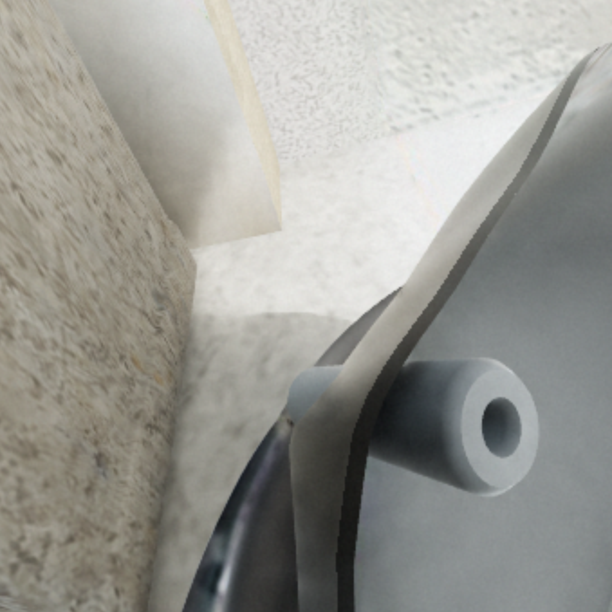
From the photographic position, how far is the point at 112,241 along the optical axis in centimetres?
36.6

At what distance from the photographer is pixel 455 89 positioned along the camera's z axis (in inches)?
24.38

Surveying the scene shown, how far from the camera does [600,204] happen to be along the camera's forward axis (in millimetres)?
138

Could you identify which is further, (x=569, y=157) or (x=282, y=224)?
(x=282, y=224)

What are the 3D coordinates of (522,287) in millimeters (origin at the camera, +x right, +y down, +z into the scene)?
(74, -7, 161)

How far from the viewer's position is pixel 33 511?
9.40 inches

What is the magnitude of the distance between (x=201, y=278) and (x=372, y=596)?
0.447 m

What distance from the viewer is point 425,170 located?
0.587 meters

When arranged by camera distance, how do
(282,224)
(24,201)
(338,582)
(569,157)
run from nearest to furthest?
(338,582)
(569,157)
(24,201)
(282,224)

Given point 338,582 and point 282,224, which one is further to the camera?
point 282,224

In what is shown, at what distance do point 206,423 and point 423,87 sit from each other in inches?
20.16

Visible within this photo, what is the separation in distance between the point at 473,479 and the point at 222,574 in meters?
0.106

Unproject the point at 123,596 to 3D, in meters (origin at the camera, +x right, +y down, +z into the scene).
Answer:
(-0.117, 0.184, 0.295)

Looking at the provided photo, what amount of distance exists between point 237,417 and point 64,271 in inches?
7.64

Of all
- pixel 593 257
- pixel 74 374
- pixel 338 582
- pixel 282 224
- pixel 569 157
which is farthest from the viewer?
pixel 282 224

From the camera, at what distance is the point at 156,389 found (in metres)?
0.383

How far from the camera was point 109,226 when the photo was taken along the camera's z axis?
36.4 cm

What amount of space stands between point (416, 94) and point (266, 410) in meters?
0.473

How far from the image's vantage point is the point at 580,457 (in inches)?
7.26

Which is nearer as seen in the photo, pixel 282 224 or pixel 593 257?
pixel 593 257

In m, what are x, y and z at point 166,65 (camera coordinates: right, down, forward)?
(-0.134, -0.231, 0.420)

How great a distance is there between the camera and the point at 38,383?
0.842ft

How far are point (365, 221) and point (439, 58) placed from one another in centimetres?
24.5
